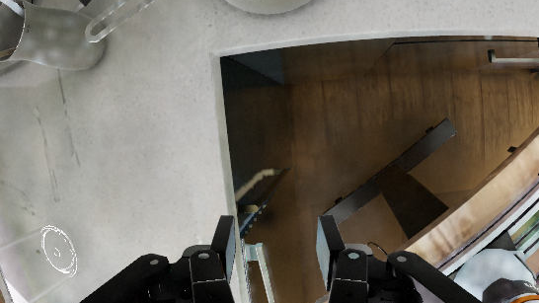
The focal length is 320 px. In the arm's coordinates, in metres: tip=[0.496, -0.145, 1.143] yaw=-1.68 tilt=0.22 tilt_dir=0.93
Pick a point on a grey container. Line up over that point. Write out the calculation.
Grey container: pixel (67, 46)
Spot straight below the gripper: (323, 124)
Offset right in the picture ~ -0.297 m
Offset up in the picture ~ 0.152 m
Picture right, in the arm's axes = (cos(yaw), sin(yaw)) = (cos(-1.68), sin(-1.68)) = (-0.109, -0.994)
Picture up, in the arm's axes = (-sin(yaw), cos(yaw)) = (0.994, -0.109)
Move = offset right * picture right + offset up * picture up = -0.297 * (-0.109, -0.994) + 0.152 * (0.994, -0.109) = (0.183, 0.279) m
New position = tip + move = (0.496, -0.145) + (0.183, 0.279) = (0.679, 0.134) m
Length of the move = sqrt(0.183**2 + 0.279**2) = 0.334 m
Lined up before moving (within 0.02 m)? 0.334 >= 0.02, so no
